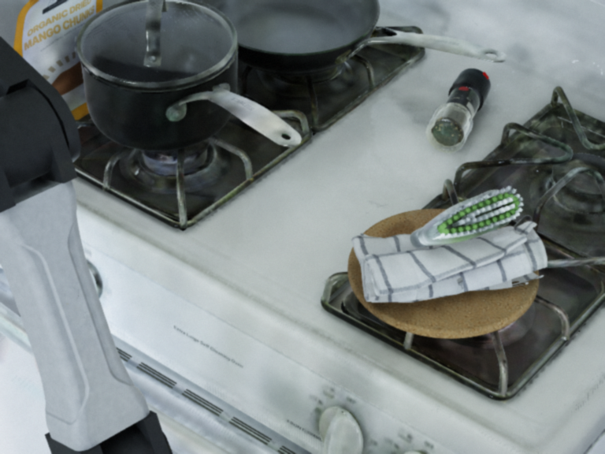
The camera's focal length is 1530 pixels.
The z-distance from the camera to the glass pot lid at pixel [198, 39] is 1.59 m.
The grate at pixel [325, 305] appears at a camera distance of 1.48 m.
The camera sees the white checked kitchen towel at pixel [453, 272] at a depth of 1.38 m.
